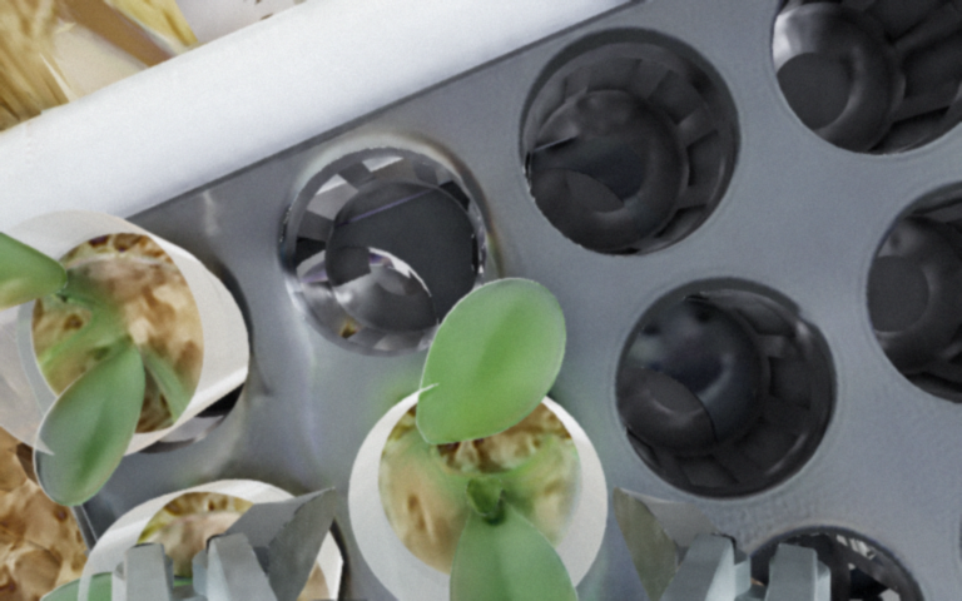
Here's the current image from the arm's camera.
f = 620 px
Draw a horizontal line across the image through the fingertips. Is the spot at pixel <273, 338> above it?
yes
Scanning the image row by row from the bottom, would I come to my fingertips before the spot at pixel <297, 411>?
yes
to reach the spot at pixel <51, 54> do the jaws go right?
no
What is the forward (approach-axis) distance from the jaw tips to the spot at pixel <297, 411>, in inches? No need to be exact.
1 in
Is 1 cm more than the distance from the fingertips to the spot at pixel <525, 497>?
no
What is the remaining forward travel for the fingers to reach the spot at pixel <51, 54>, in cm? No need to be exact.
5 cm
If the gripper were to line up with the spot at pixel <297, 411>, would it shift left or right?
left
